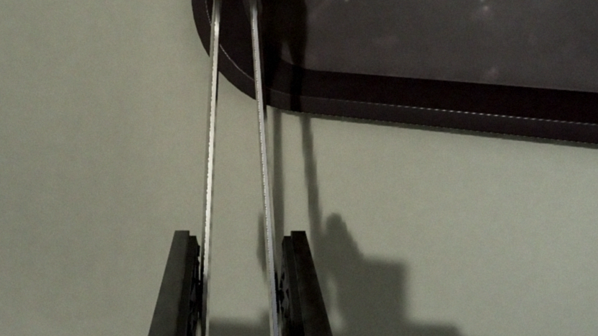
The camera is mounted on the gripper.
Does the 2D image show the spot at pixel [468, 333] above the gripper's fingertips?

no

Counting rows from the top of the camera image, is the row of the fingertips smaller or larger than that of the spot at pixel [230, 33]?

larger

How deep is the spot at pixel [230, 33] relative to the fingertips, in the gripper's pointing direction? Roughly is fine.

10 cm

